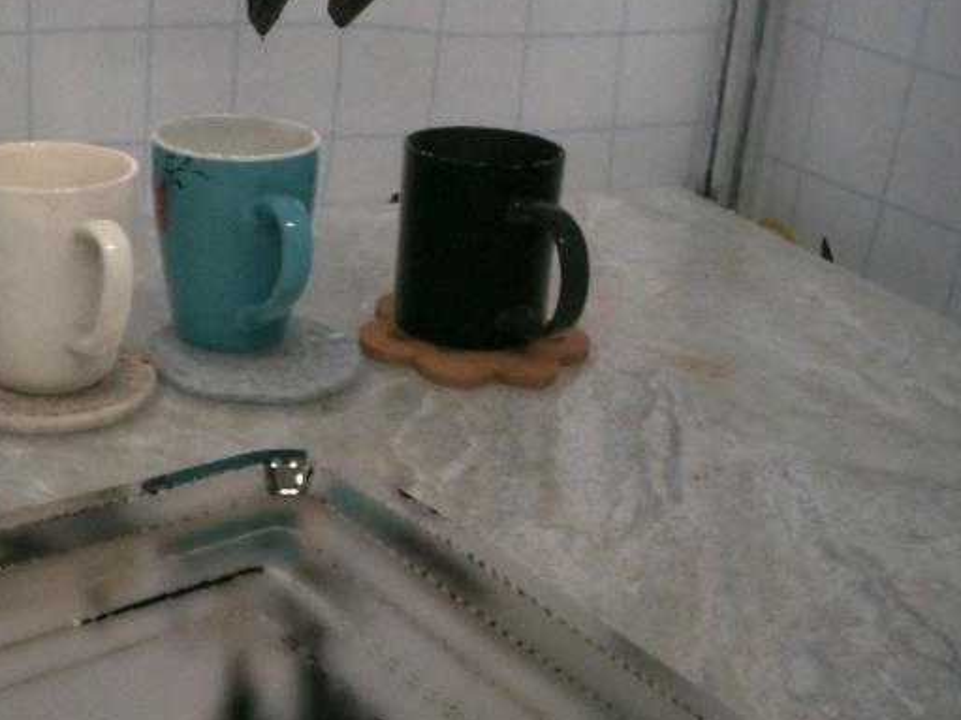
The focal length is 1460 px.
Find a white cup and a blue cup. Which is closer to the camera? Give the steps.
White cup: pixel (21, 264), depth ≈ 62.4 cm
Blue cup: pixel (241, 260), depth ≈ 69.0 cm
Depths: 62.4 < 69.0
Closer: white cup
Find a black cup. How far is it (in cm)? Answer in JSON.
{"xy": [486, 207], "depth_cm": 70.4}
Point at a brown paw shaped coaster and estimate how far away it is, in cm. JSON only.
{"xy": [441, 367], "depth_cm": 71.6}
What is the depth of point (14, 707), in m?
0.458
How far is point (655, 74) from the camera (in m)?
1.088
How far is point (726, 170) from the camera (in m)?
1.099
